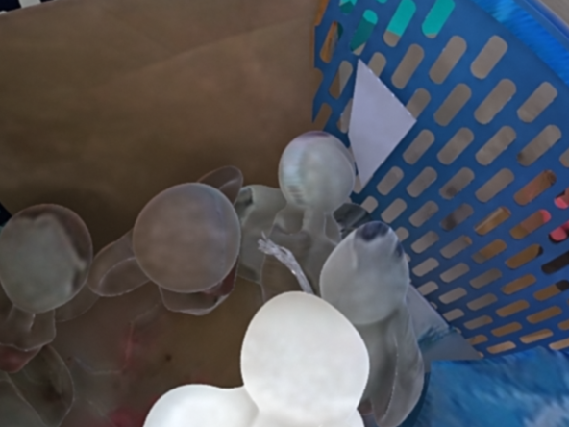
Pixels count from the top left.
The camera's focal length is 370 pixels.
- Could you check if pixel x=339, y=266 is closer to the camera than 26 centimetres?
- yep
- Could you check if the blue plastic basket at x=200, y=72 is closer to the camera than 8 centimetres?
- nope
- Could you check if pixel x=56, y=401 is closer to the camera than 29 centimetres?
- yep
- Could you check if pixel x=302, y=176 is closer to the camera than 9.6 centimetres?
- nope
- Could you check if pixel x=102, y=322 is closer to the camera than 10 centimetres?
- nope
